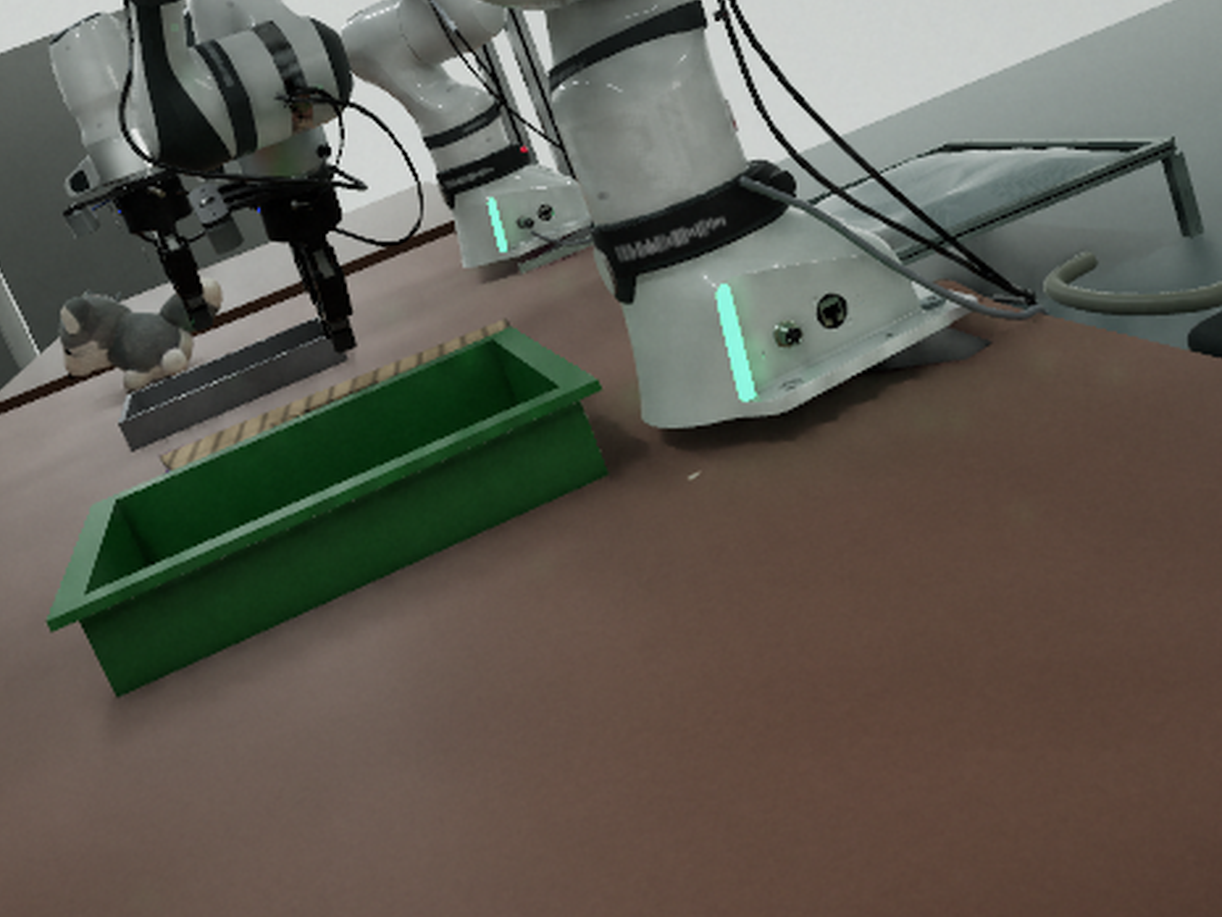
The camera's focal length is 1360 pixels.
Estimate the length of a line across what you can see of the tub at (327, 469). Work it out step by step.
True span ≈ 37.4 cm
Opposite edges: (47, 627), (598, 378)
Span in pixels = sqrt((598 - 47)^2 + (627 - 378)^2) = 605 px
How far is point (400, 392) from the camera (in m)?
1.130
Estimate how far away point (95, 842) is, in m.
0.674
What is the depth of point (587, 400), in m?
1.120
